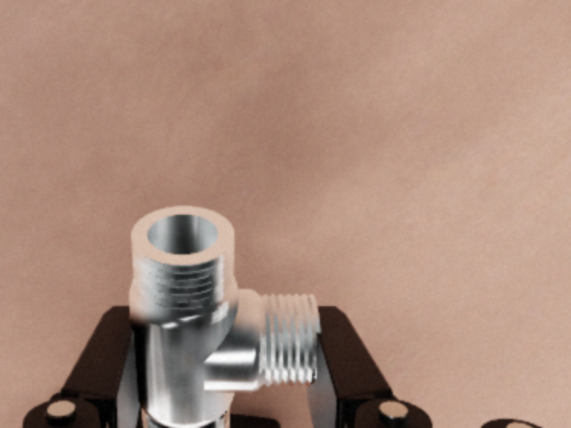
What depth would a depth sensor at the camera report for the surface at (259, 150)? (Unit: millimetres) 187
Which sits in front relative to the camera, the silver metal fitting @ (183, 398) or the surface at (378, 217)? silver metal fitting @ (183, 398)
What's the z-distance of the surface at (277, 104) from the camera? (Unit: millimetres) 181
